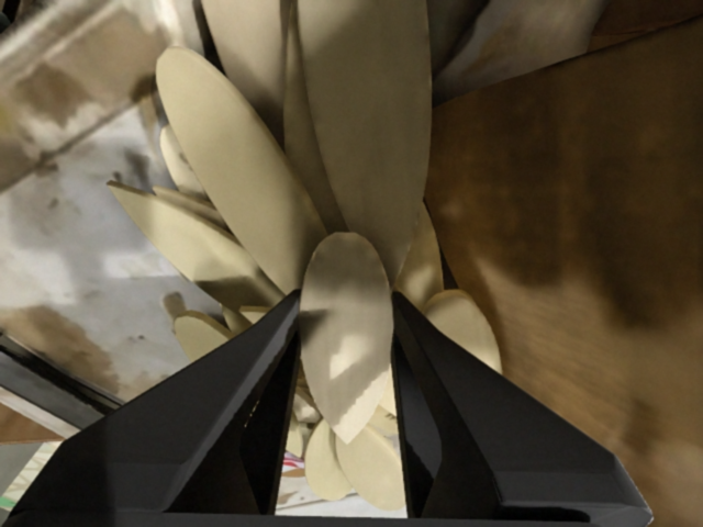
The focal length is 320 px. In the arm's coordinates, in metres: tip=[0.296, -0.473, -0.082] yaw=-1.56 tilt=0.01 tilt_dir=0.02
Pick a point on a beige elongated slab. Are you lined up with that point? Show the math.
Beige elongated slab: at (200, 205)
Where the gripper would land: (347, 289)
Offset right in the picture ≈ -0.056 m
Offset up in the picture ≈ 0.027 m
Picture right, in the arm's axes = (cos(yaw), sin(yaw)) = (cos(-1.56), sin(-1.56)) = (0.011, -1.000)
Picture up, in the arm's axes = (-sin(yaw), cos(yaw)) = (1.000, 0.011)
Move = offset right × picture right + offset up × picture up = -0.056 × (0.011, -1.000) + 0.027 × (1.000, 0.011) = (0.026, 0.056) m
Target = tip + move = (0.296, -0.473) + (0.026, 0.056) = (0.322, -0.417) m
Distance to move = √(0.026² + 0.056²) = 0.062 m
Lined up (within 0.02 m)? 0.062 ≥ 0.02, so no
